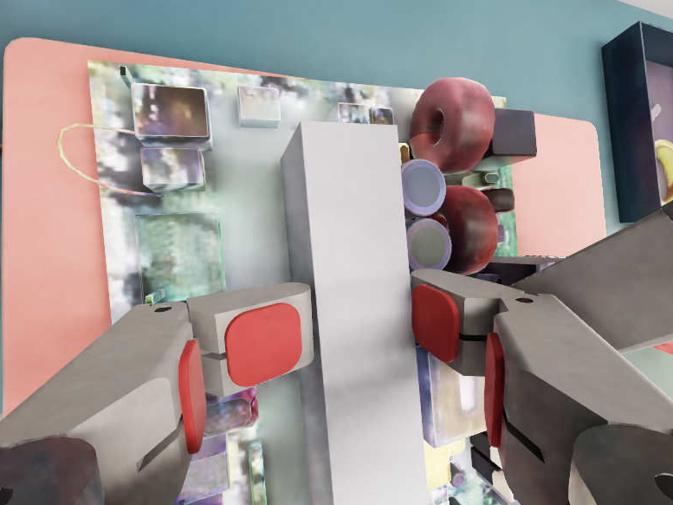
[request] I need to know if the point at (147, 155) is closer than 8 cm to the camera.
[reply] No
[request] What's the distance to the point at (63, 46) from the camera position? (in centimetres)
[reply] 18.7 cm
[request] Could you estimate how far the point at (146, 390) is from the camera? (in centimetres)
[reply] 7.9 cm
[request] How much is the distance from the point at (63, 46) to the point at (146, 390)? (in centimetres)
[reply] 21.5 cm
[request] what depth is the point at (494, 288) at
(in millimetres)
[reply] 135 mm
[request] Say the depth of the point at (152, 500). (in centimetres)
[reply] 8.3 cm
